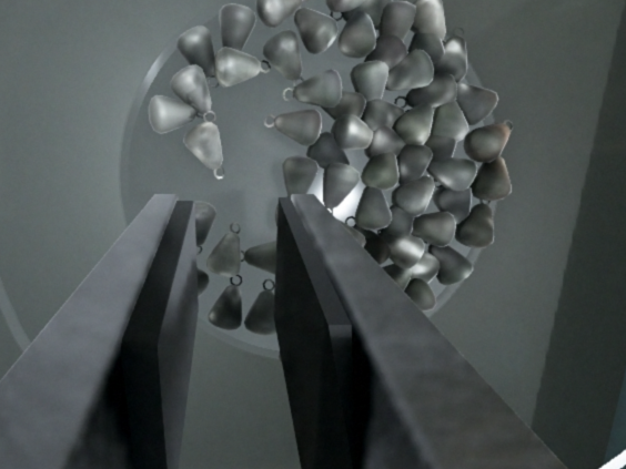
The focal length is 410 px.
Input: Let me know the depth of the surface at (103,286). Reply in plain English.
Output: In camera coordinates, the surface at (103,286) has a depth of 0.038 m.
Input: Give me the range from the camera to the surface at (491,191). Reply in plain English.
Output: The distance from the camera to the surface at (491,191) is 0.109 m.
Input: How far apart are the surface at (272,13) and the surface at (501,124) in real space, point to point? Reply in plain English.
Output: A string stretched from the surface at (272,13) to the surface at (501,124) would measure 0.062 m.
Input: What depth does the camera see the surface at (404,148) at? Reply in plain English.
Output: The image puts the surface at (404,148) at a depth of 0.107 m.
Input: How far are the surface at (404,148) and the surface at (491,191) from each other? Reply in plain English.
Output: Taking depth into account, the surface at (404,148) and the surface at (491,191) are 0.023 m apart.
